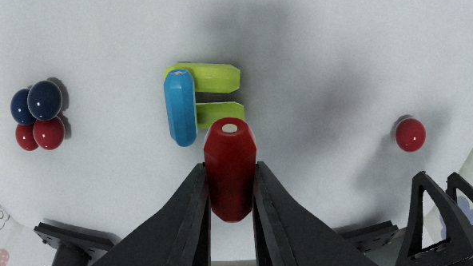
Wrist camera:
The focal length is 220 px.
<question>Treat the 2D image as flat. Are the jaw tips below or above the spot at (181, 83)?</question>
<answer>below</answer>
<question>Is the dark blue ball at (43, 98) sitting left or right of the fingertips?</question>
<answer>left</answer>
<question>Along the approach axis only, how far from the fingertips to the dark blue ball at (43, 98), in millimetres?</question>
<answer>57 mm</answer>
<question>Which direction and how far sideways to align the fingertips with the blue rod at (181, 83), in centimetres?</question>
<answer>2.8 cm to the left</answer>
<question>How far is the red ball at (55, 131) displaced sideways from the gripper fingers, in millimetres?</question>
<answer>167 mm to the left</answer>
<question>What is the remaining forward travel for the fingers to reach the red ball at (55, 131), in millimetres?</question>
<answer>62 mm</answer>
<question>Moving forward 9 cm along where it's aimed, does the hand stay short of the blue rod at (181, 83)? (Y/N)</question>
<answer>N</answer>
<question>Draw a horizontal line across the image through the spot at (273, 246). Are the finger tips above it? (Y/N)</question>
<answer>Y</answer>
